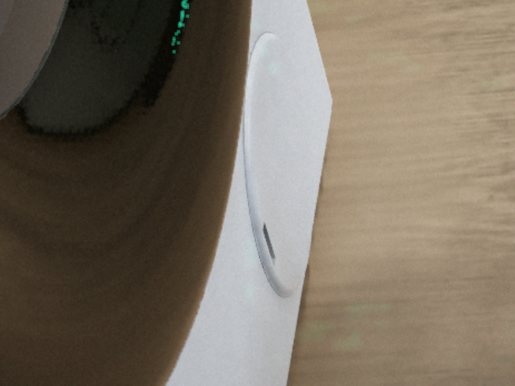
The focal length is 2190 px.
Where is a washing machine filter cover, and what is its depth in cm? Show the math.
Location: (283, 122)
Edges: (268, 33), (288, 294)
Size in pixels = sqrt((288 - 268)^2 + (294 - 33)^2) = 262 px
Real size ≈ 10.9 cm
Distance = focal length * real size / size in pixels = 2190 * 10.9 / 262 = 91.1 cm
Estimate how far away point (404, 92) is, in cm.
105.7
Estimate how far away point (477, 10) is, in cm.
109.3
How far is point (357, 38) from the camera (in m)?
1.10
